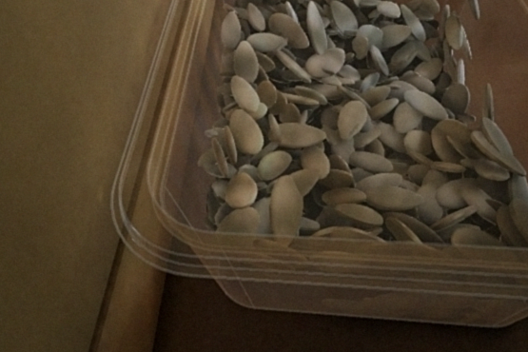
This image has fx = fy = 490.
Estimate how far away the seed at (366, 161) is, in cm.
16.7
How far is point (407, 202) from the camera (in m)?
0.150
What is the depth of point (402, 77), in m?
0.210
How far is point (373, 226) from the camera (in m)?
0.145
